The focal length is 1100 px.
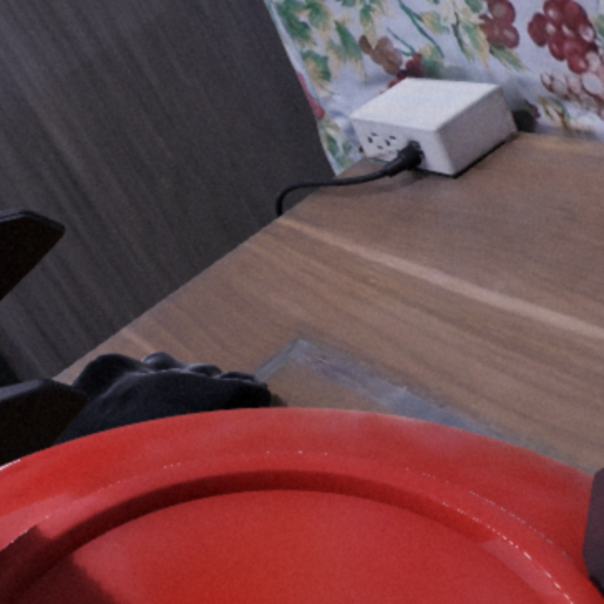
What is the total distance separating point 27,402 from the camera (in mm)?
237

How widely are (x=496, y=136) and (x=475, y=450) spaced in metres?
0.790

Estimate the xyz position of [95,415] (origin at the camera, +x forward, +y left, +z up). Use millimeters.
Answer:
(655, 123, -68)

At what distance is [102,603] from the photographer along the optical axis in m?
0.101

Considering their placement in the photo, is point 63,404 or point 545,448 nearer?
point 63,404

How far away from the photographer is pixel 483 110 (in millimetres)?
881

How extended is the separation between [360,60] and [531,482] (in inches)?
38.16

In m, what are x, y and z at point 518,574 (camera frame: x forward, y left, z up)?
(0.104, -0.021, -0.026)

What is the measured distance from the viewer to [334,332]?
77.0cm

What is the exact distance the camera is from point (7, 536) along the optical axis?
4.44 inches

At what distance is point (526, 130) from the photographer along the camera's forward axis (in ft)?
3.044

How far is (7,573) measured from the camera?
102mm

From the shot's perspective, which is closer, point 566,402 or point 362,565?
point 362,565

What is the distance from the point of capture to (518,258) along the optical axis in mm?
738

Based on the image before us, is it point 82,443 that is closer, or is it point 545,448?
point 82,443

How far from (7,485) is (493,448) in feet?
0.186

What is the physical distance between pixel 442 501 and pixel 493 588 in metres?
0.011

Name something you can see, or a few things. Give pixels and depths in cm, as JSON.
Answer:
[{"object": "white power strip box", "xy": [440, 133], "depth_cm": 86.8}]
